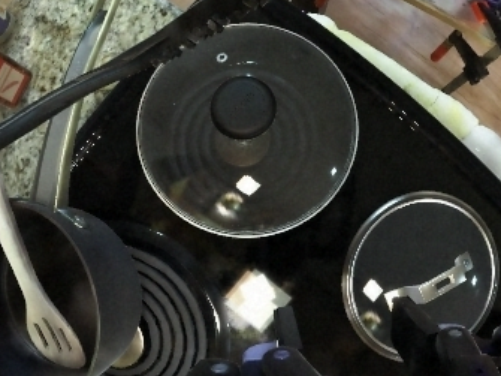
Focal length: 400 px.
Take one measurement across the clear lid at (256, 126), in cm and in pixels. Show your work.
Real size ≈ 20.4 cm
Edges: (149, 181), (346, 82)
Size in the image = √((346 − 149)² + (181 − 82)²) = 220 px
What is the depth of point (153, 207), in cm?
38.6
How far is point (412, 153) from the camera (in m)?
0.393
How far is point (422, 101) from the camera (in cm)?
46.4
